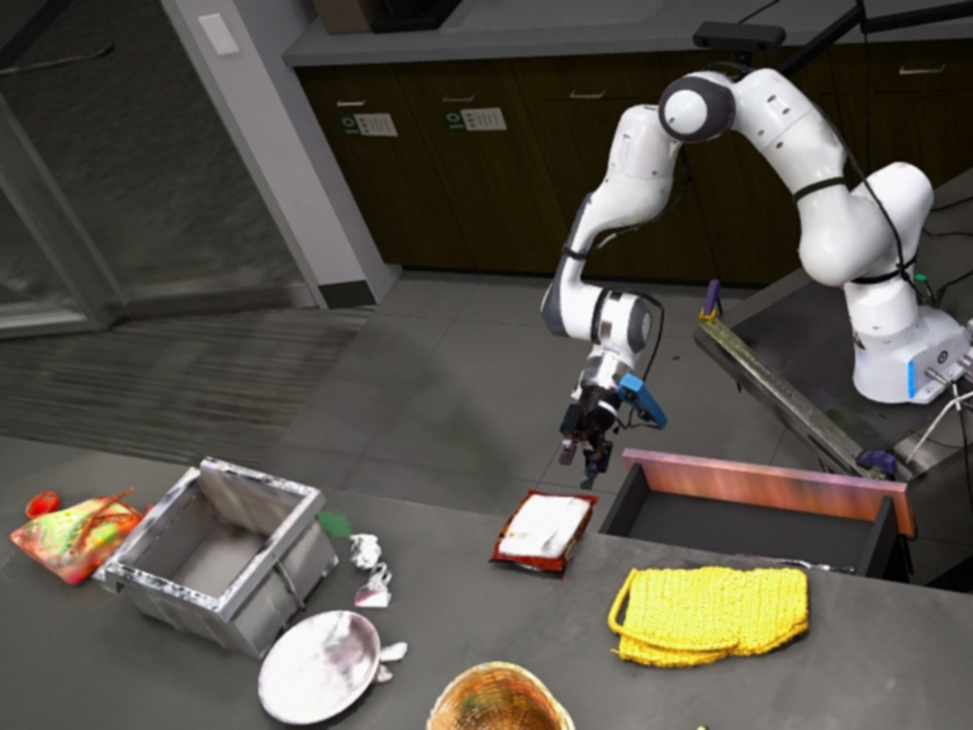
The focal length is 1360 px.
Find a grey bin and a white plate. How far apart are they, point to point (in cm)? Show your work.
Grey bin: pixel (224, 530), depth ≈ 254.8 cm
White plate: pixel (311, 664), depth ≈ 222.8 cm
Gap across the image ≈ 27.5 cm
Depth gap = 254.8 − 222.8 = 32.0 cm
Distance = √(gap across the image² + depth gap²) = √(27.5² + 32.0²) = 42.2 cm
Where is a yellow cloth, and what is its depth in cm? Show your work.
Position in the image: (663, 601)
Opposite edges: (608, 618), (808, 615)
Apparent size = √((808 − 608)² + (618 − 615)²) = 200 px
Real size ≈ 30.5 cm
Depth = focal length × real size / apparent size = 1360 × 30.5 / 200 = 207.4 cm
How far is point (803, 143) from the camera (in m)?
2.12
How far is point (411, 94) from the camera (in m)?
3.99
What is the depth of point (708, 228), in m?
3.85
